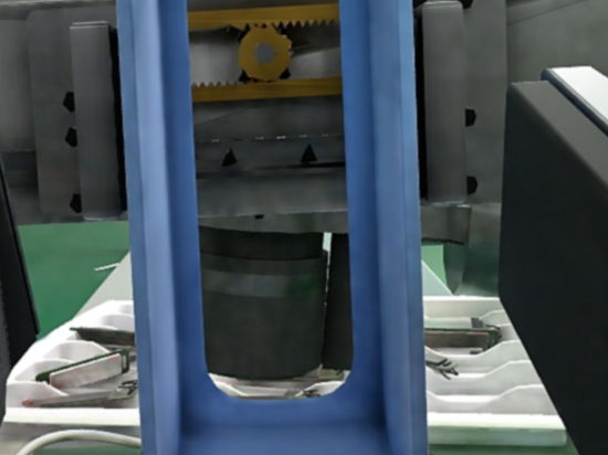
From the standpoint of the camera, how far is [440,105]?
0.349ft

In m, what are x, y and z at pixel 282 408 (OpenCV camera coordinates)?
(-0.003, 0.021, 0.119)

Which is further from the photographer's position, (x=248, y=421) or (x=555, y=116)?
(x=248, y=421)

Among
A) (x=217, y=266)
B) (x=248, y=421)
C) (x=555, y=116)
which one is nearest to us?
(x=555, y=116)

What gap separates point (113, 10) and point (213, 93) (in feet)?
0.08

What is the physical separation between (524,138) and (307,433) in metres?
0.05

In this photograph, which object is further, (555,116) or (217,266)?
(217,266)

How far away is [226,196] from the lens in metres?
0.20

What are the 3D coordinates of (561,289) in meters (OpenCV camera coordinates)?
(0.017, 0.004, 0.072)

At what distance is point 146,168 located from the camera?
3.84 inches

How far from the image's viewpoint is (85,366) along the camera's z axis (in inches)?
25.43

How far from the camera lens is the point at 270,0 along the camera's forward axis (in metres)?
0.20

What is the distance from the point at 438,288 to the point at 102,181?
89.6 cm

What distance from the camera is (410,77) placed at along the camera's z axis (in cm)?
9.4

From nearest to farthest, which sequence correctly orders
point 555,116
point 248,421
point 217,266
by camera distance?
point 555,116
point 248,421
point 217,266

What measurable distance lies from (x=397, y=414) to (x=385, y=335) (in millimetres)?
10

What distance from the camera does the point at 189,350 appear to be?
0.12m

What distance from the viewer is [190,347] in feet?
0.39

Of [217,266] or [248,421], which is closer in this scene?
[248,421]

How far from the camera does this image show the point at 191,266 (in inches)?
4.62

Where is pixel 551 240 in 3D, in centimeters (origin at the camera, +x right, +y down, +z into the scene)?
(1.7, 0.1, 7.3)

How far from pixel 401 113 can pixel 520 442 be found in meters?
0.49
